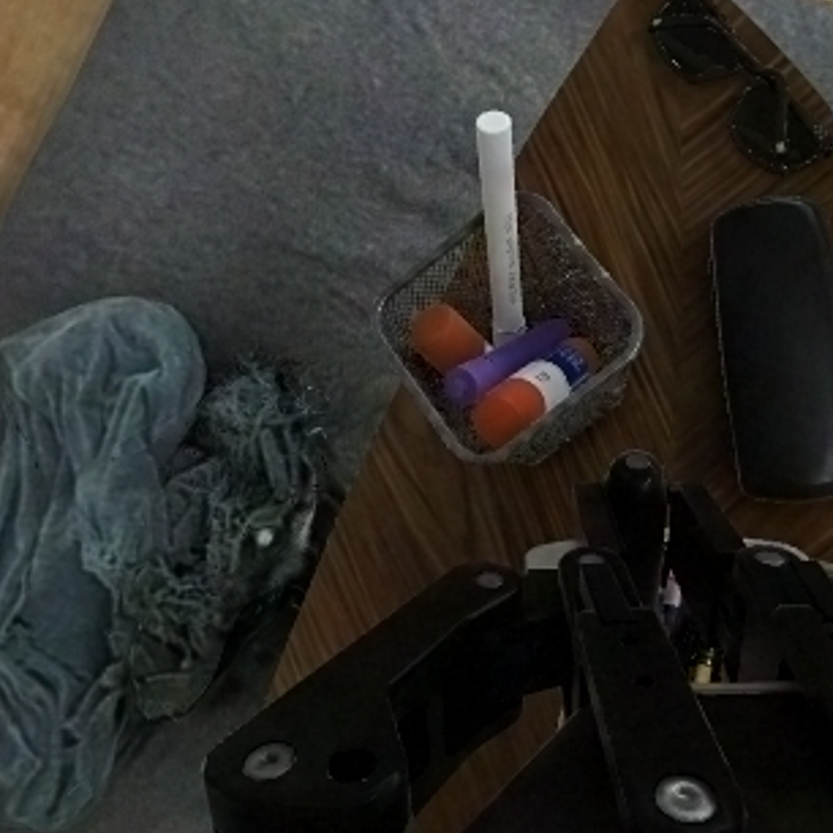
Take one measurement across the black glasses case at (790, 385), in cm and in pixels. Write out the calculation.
Actual span ≈ 15.8 cm
Edges: (769, 196), (803, 503)
Span in pixels = √((803 − 769)² + (503 − 196)²) = 309 px
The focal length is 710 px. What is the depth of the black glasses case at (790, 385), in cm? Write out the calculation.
Depth = focal length × actual span / span in pixels = 710 × 15.8 / 309 = 36.3 cm
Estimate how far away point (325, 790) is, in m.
0.077
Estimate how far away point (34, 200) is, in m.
1.057
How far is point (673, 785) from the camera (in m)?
0.072
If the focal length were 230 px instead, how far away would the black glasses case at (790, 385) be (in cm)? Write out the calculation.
Depth = focal length × actual span / span in pixels = 230 × 15.8 / 309 = 11.8 cm
